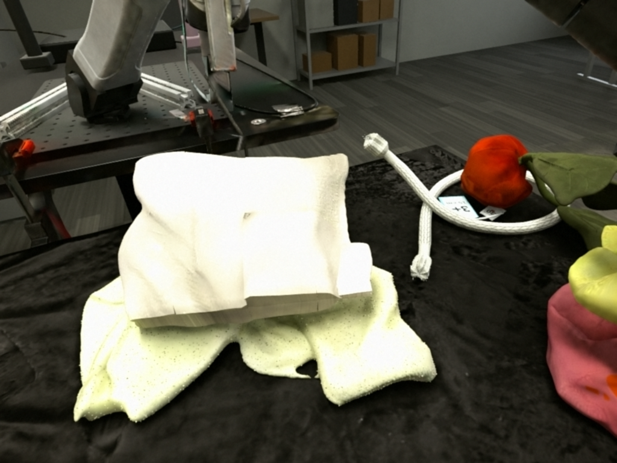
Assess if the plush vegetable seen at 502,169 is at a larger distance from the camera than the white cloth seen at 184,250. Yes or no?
Yes.
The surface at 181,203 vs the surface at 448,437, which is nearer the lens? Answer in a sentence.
Weighing the surface at 181,203 against the surface at 448,437 for camera distance, the nearer is the surface at 448,437.
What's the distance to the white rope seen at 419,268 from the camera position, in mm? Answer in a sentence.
The image puts the white rope seen at 419,268 at a depth of 351 millimetres.
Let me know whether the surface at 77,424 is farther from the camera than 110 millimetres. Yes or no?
Yes.
